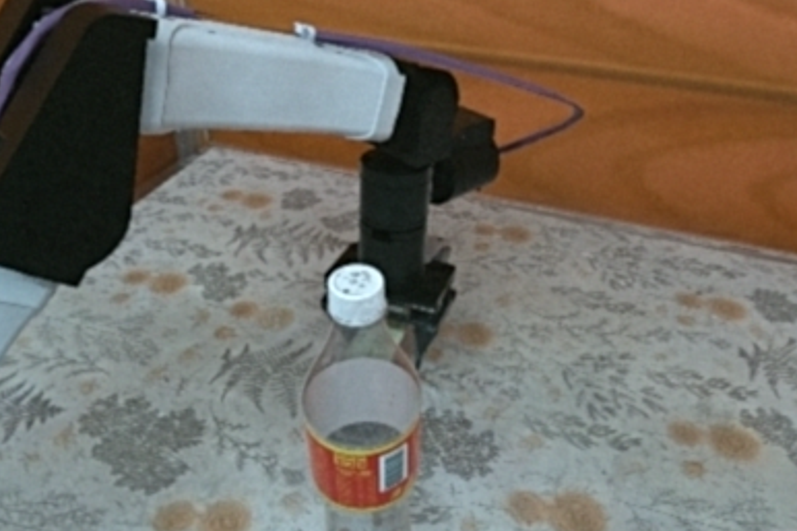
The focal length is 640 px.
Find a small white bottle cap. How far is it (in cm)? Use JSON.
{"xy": [362, 288], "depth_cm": 32.2}
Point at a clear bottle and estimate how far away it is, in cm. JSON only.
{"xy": [366, 397], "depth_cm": 34.3}
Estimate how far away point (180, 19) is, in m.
0.324
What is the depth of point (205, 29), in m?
0.328
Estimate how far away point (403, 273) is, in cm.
52.3
